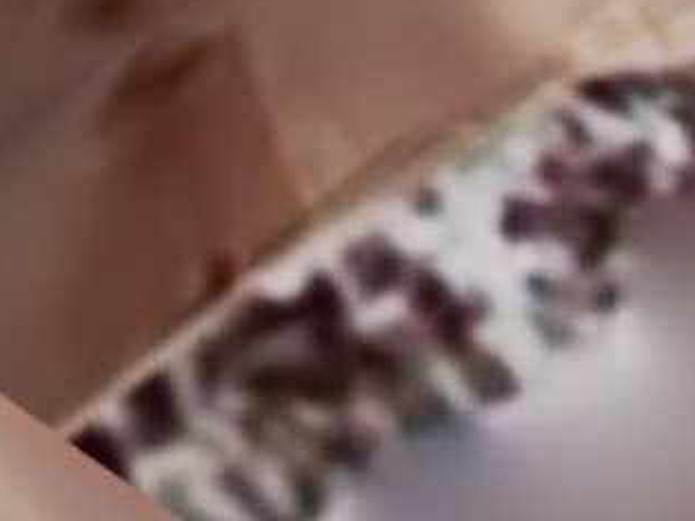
Q1. Could you estimate how far the surface at (398, 83) is from the camera? Round it.
A1. about 63 cm

Q2. What's the camera depth reading for the surface at (109, 466)? Round it.
A2. about 55 cm

Q3. distance from camera to the surface at (214, 393)? Round it.
A3. about 56 cm

